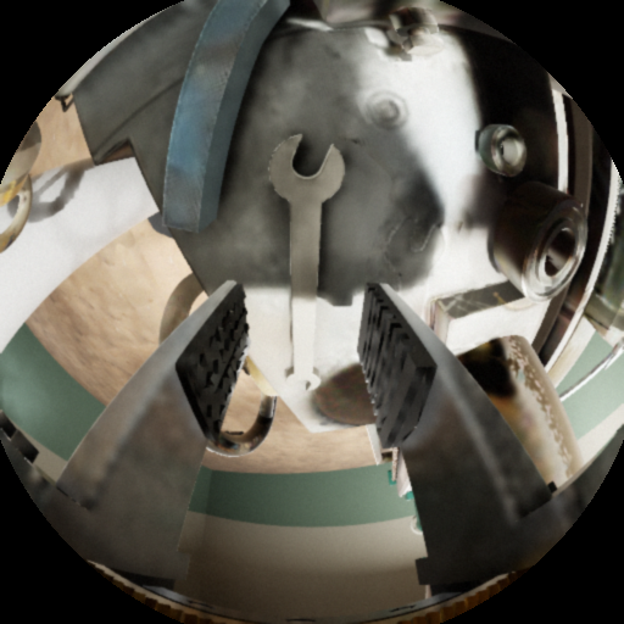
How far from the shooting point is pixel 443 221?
0.235 ft

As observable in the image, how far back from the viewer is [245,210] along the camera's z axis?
70mm

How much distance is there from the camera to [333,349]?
113mm

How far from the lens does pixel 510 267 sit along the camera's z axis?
2.67 inches

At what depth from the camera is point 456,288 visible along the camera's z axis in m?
0.090

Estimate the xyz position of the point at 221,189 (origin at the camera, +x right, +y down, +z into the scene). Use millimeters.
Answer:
(-30, -40, 65)

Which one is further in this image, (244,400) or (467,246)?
(244,400)

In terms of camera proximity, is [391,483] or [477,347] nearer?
[477,347]

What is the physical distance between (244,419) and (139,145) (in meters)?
2.027

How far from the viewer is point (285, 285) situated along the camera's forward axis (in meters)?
0.090

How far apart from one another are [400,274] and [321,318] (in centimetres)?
3.8

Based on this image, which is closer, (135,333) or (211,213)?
(211,213)

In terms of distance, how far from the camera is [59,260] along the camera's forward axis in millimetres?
165

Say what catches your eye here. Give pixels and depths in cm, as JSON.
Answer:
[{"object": "small steel spanner", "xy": [322, 184], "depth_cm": 6.0}, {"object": "small round nut", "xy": [486, 143], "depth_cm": 4.6}, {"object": "dark ring bearing", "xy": [536, 254], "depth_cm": 5.6}]

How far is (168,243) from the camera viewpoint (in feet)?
2.591

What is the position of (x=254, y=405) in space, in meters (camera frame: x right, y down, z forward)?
(-0.425, 0.685, 1.577)

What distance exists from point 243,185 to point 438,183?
0.065 metres

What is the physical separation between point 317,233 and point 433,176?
45mm
